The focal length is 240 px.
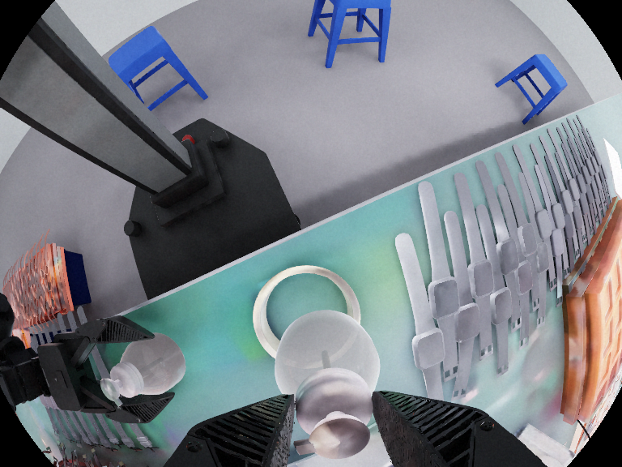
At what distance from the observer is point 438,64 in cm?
116.3

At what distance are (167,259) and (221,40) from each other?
4.812 feet

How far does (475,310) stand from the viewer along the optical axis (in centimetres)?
22.5

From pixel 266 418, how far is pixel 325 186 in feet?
3.272

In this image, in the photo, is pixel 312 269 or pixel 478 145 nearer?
pixel 312 269

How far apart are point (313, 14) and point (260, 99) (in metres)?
0.644

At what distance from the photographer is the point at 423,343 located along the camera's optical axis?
220 mm

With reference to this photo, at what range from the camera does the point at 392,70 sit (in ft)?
3.716

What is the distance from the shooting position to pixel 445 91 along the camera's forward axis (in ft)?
3.697

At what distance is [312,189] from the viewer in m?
1.019

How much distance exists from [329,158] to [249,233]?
0.554 meters

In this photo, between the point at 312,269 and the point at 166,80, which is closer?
the point at 312,269

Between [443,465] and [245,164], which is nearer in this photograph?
[443,465]

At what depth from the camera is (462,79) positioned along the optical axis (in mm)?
1153

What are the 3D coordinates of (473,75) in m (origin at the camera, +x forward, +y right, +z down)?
(1.168, 1.166, -1.131)

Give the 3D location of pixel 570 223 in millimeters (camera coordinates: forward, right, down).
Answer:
(245, 467, -18)

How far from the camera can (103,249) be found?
3.151 feet
